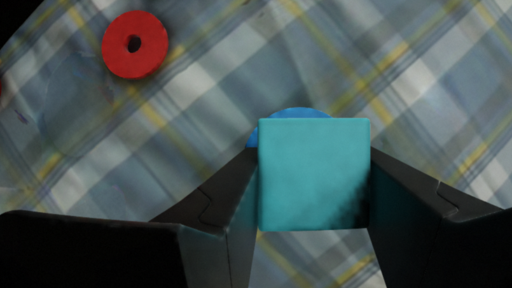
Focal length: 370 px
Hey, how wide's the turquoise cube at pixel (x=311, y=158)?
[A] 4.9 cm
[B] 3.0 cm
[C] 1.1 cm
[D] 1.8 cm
[B] 3.0 cm
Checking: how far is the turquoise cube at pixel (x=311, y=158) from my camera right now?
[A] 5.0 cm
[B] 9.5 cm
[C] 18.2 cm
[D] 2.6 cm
[B] 9.5 cm
